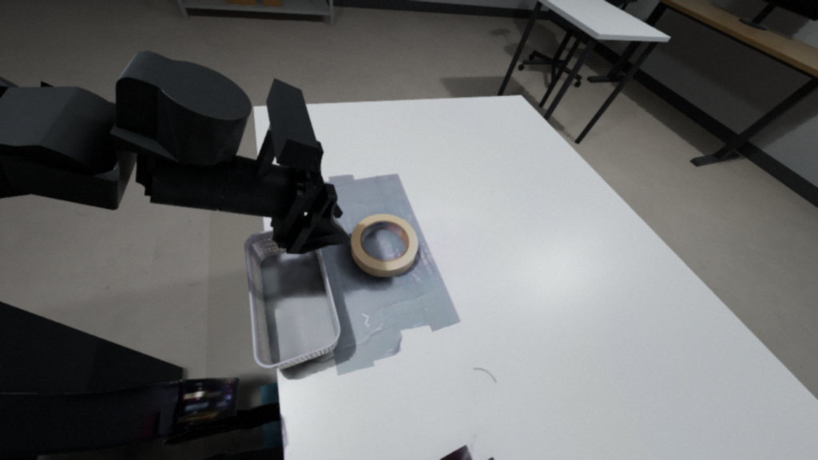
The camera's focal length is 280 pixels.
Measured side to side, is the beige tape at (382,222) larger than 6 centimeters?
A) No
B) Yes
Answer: B
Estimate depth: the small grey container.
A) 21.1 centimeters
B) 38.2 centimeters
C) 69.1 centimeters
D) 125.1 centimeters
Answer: B
